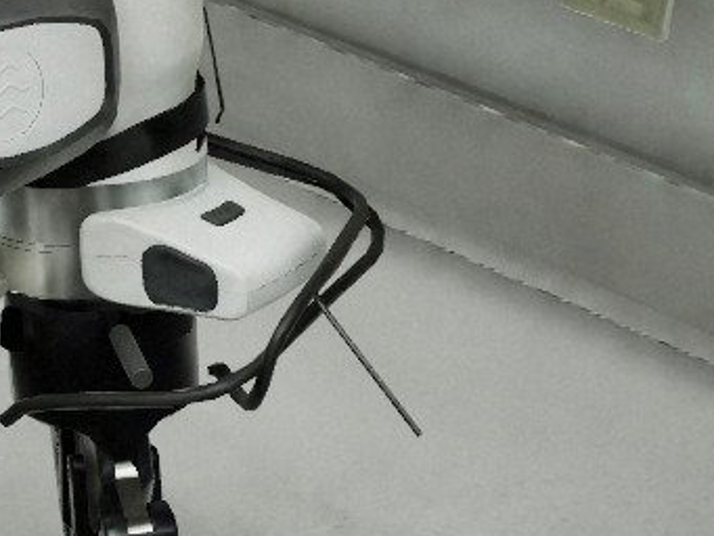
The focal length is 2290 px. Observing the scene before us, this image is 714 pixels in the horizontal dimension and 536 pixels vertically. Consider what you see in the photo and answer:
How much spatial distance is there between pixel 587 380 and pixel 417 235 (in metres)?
0.172

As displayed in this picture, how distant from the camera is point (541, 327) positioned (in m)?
1.363

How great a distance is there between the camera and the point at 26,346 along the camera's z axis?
887mm

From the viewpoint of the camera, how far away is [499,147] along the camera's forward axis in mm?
1383

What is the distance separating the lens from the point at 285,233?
864mm

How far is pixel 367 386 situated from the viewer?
51.31 inches

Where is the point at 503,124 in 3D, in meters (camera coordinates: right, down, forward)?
(0.088, -0.086, 1.373)

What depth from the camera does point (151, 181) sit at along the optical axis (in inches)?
33.57

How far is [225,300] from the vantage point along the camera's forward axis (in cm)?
83.8

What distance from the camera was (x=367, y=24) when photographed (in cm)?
142.8

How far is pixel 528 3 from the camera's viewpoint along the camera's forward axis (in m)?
1.348

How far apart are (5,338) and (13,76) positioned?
14.7cm

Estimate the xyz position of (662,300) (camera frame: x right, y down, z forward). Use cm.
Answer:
(18.2, 1.9, 135.9)

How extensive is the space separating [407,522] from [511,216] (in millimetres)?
266

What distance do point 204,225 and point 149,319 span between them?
48mm

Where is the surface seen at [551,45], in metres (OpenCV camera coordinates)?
(0.115, -0.132, 1.351)
